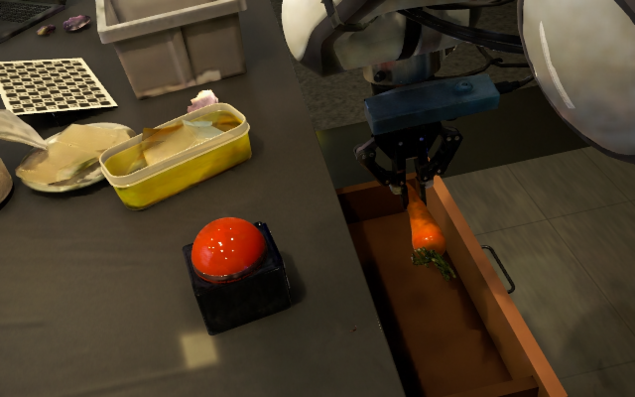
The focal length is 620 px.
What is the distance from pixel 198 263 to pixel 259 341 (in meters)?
0.12

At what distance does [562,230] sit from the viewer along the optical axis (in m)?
2.10

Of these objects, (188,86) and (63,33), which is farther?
(63,33)

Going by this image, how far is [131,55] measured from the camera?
1.19 m

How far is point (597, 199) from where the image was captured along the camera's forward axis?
2.20 meters

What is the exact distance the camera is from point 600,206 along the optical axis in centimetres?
216.8

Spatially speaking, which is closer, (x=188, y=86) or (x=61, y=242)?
(x=61, y=242)

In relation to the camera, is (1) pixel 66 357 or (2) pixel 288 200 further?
(2) pixel 288 200

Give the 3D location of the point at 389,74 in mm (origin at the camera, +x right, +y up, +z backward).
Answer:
(78, 134, -670)

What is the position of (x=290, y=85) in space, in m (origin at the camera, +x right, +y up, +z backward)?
(-0.054, 0.223, -1.225)

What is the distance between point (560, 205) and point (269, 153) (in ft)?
4.90

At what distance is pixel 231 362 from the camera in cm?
71.6

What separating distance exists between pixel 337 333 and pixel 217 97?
25.65 inches

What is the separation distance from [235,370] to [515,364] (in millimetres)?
348

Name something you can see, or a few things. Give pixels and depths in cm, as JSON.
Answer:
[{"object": "black box", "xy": [227, 297], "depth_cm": 72.3}, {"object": "calibration board", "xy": [32, 81], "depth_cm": 129.5}, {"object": "orange carrot", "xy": [426, 240], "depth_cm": 71.6}, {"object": "yellow plastic container", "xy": [230, 153], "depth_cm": 100.4}]

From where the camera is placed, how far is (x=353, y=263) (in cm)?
81.6

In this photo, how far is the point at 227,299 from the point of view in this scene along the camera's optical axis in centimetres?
72.5

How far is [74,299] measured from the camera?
2.728ft
